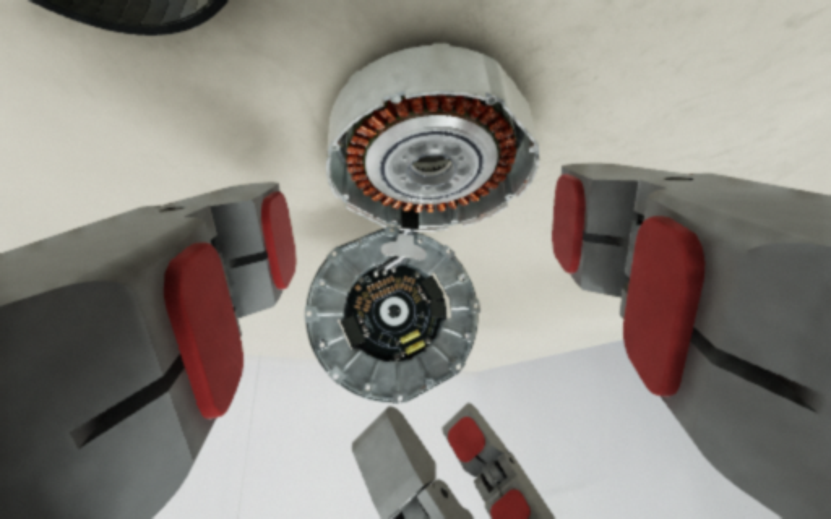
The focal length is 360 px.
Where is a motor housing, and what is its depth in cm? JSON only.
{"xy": [422, 85], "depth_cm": 12.5}
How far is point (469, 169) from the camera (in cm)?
17.0
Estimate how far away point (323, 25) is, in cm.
13.2
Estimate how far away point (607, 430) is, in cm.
118.5
